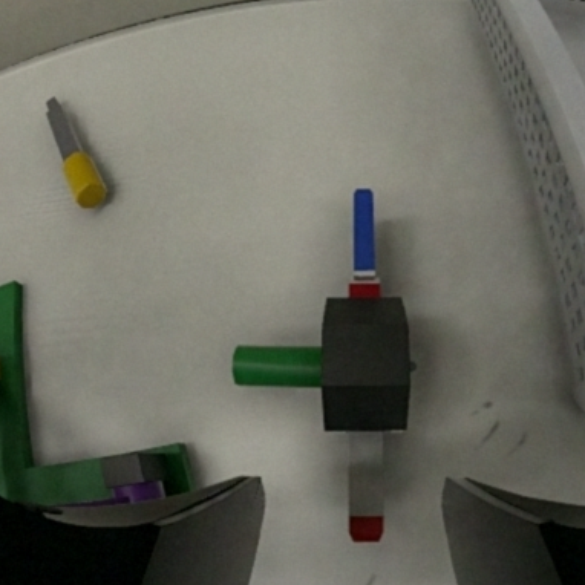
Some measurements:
camera-nearest of the black hexagonal block at <363, 356> and the grey rod at <84, 193> ... The black hexagonal block.
farther from viewpoint the spot at <34, 363> vs the block hub at <362, 529> ... The spot at <34, 363>.
more distant: the spot at <406, 447> or the spot at <299, 146> ... The spot at <299, 146>.
sensor-to-green cylinder at <265, 368> distance ... 6.2 inches.
the spot at <544, 391> camera depth ... 6.5 inches.
the spot at <524, 19> z-depth ... 4.1 inches.
